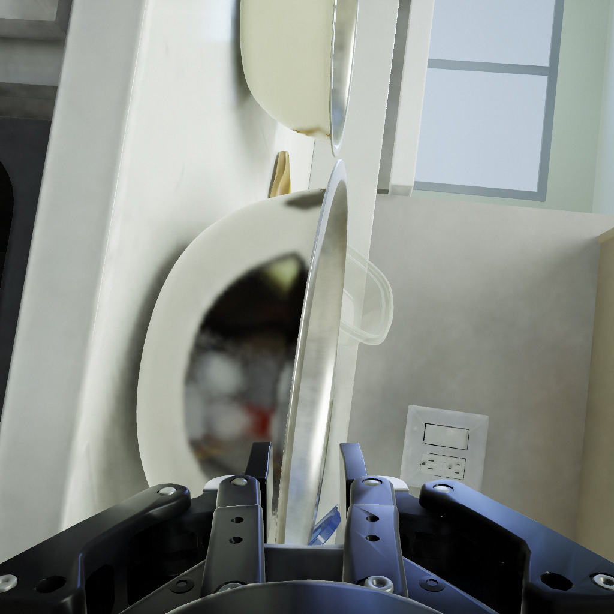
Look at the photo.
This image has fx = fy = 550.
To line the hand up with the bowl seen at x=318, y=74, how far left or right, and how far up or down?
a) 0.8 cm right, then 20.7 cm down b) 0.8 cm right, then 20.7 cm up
b)

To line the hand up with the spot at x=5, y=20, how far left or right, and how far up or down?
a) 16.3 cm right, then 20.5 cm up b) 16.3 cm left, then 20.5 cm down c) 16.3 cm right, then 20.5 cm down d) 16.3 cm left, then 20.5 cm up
d)

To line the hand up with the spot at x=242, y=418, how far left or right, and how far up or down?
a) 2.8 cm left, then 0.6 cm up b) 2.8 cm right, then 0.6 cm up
a)

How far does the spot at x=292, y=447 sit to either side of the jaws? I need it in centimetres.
0.6 cm left

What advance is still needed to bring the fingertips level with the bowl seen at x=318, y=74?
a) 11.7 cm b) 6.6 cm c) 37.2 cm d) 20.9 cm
d)

